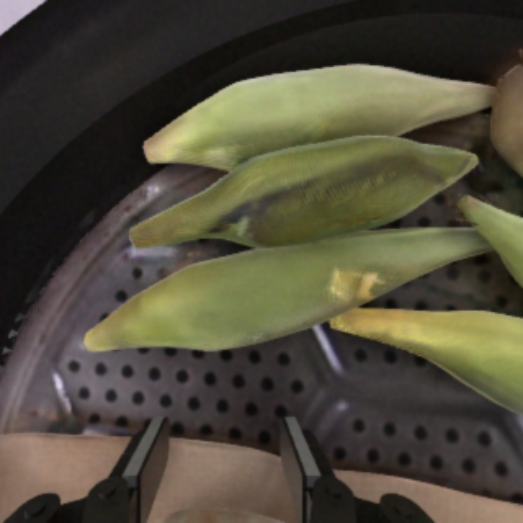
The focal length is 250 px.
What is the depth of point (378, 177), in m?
0.107
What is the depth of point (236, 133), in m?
0.118
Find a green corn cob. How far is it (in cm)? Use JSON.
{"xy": [218, 134], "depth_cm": 12.0}
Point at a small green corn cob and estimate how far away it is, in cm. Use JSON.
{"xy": [306, 198], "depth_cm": 10.5}
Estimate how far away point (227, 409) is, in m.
0.144
